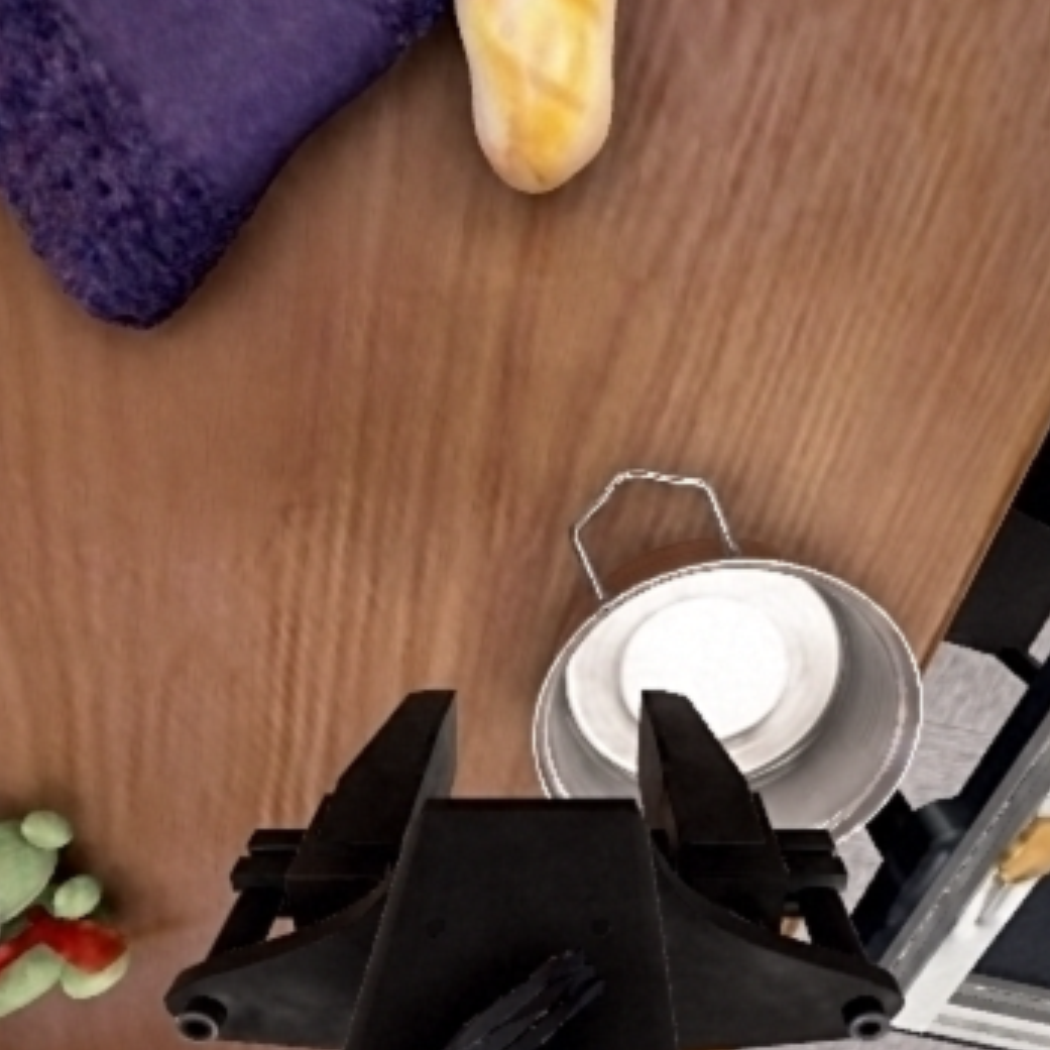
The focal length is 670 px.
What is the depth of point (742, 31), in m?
0.145
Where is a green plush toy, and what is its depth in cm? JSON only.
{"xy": [4, 960], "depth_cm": 19.5}
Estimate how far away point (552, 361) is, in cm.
16.9
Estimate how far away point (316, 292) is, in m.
0.162
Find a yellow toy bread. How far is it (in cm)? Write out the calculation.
Pixel: (537, 146)
Edges: (472, 89), (611, 89)
Span in the image = 611 - 472 = 139 px
Actual span: about 2.7 cm
Depth = focal length * actual span / span in the image = 670 * 2.7 / 139 = 13.0 cm
